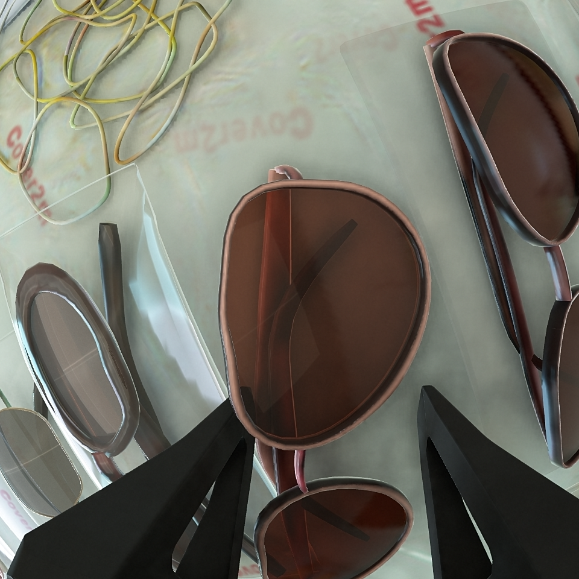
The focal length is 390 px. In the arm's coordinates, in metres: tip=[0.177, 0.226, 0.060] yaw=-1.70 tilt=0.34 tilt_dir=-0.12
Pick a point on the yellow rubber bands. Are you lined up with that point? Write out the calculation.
Yellow rubber bands: pixel (170, 60)
Going straight down, the gripper lands at: (337, 382)
Error right in the image ~ -0.055 m
Error up in the image ~ 0.110 m
Image right, in the arm's axes = (cos(yaw), sin(yaw)) = (cos(-1.70), sin(-1.70)) = (-0.129, -0.992)
Image up, in the arm's axes = (-sin(yaw), cos(yaw)) = (0.992, -0.129)
Move = error right * image right + error up * image up = -0.055 * (-0.129, -0.992) + 0.110 * (0.992, -0.129) = (0.116, 0.040) m
Goal = tip + move = (0.177, 0.226) + (0.116, 0.040) = (0.293, 0.266) m
Distance to move = sqrt(0.116**2 + 0.040**2) = 0.123 m
Lined up (within 0.02 m)? 0.123 >= 0.02, so no
